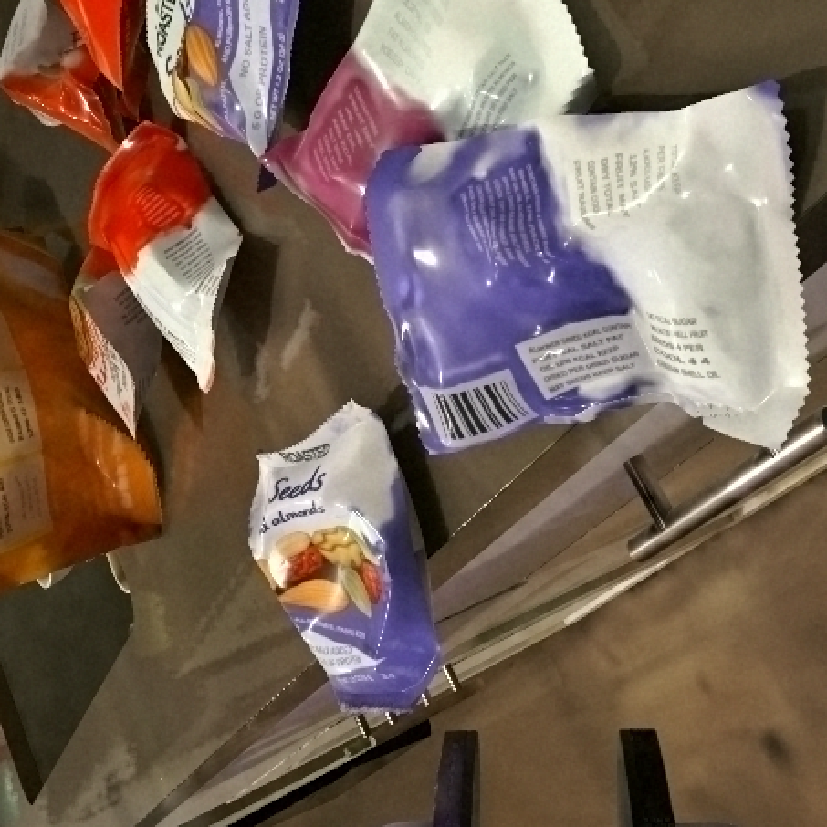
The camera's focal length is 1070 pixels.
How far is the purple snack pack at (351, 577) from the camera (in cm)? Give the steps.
Actual size ≈ 9.1 cm
Endpoints: (300, 442), (402, 711)
Size in pixels = sqrt((402 - 300)^2 + (711 - 442)^2) = 288 px
Depth = focal length * actual size / size in pixels = 1070 * 9.1 / 288 = 33.8 cm
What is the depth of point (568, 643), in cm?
192.8
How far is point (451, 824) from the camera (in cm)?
16.9
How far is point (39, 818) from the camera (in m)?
1.137
